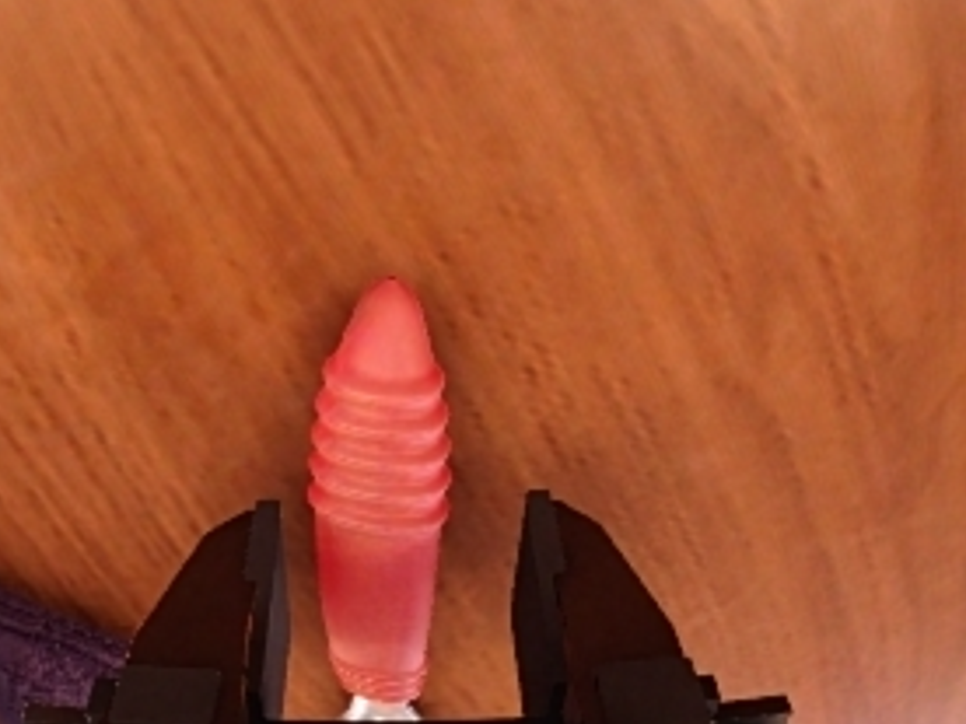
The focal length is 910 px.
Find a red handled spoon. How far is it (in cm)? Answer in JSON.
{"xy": [383, 477], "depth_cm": 12.6}
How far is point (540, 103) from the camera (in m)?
0.118
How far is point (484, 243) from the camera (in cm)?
12.8
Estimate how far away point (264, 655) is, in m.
0.107
